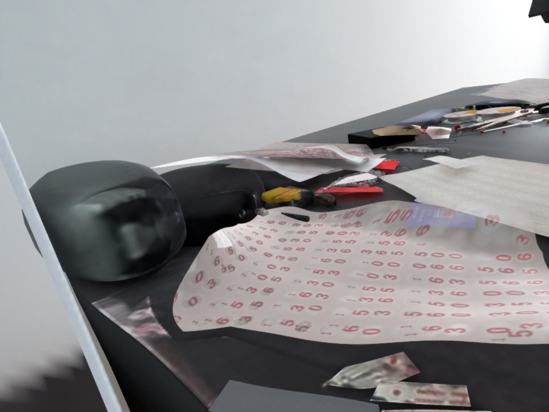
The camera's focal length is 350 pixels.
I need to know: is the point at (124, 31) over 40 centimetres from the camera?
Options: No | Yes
Yes
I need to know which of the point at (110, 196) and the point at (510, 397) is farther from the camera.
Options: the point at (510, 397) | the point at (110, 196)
the point at (110, 196)
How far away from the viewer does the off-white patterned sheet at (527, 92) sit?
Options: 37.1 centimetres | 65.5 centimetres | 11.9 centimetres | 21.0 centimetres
65.5 centimetres
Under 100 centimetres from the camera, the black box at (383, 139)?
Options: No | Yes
Yes
